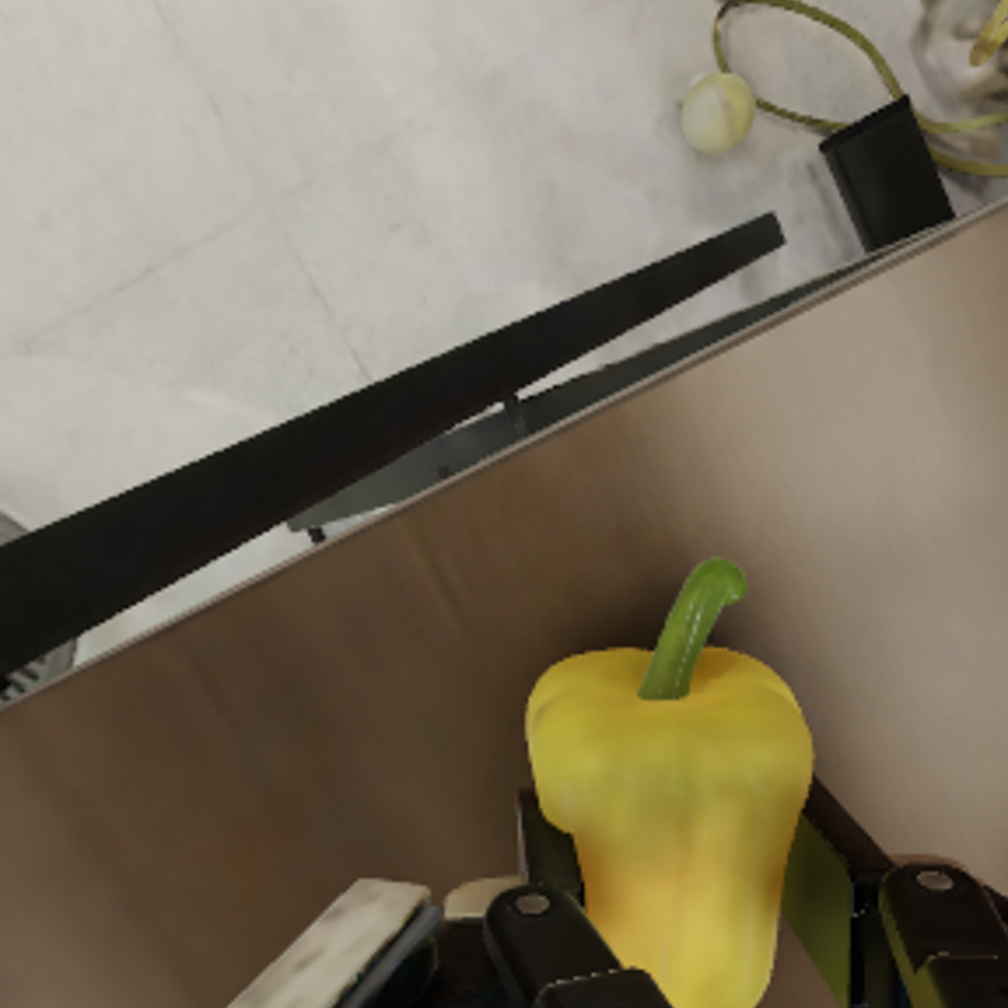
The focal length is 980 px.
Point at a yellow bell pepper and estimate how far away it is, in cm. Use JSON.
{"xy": [680, 778], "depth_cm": 14.2}
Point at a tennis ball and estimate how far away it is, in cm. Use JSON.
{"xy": [722, 120], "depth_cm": 78.3}
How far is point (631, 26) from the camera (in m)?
0.82
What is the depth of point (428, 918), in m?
0.12
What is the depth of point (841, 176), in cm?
79.9
